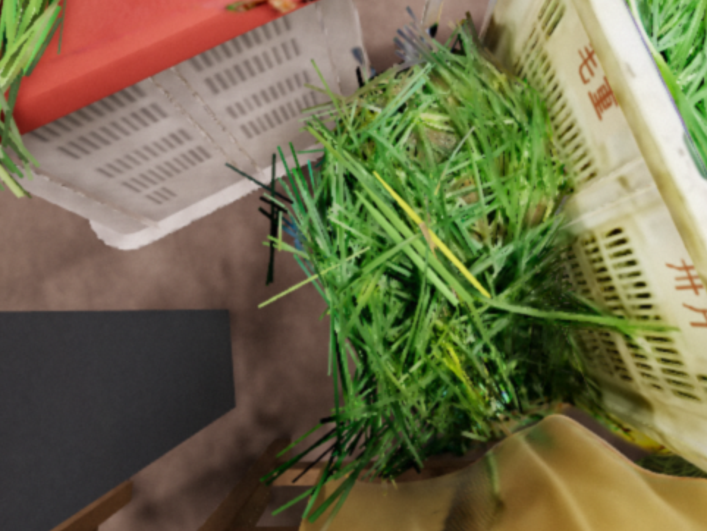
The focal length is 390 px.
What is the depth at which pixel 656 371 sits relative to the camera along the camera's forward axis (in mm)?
366

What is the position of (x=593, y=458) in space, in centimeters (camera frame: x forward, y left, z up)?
(26.9, -17.6, -13.9)

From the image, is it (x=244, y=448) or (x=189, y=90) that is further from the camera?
(x=244, y=448)

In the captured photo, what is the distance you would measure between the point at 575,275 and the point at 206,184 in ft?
1.721

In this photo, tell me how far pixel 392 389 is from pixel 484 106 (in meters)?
0.304

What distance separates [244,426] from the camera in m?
0.595

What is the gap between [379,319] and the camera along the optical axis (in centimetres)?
35.9

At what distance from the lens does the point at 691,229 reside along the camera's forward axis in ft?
0.789

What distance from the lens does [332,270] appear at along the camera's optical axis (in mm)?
363

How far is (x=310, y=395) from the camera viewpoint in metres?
0.590

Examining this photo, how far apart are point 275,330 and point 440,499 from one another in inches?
14.29

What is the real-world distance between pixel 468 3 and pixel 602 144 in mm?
458

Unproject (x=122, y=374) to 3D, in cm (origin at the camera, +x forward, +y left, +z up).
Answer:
(36.8, 19.2, -9.2)

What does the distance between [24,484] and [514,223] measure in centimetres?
41.6

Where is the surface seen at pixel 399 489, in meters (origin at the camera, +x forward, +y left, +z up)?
(0.356, -0.046, -0.199)

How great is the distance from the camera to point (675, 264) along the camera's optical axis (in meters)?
0.291

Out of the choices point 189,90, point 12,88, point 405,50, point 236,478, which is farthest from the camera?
point 236,478

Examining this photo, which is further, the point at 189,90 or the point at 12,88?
the point at 189,90

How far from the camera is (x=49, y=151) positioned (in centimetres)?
42.5

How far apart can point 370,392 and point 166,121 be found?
361mm

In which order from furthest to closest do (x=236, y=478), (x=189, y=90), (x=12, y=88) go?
(x=236, y=478), (x=189, y=90), (x=12, y=88)

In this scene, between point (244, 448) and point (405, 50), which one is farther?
point (244, 448)

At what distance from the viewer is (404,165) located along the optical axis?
37.2 cm
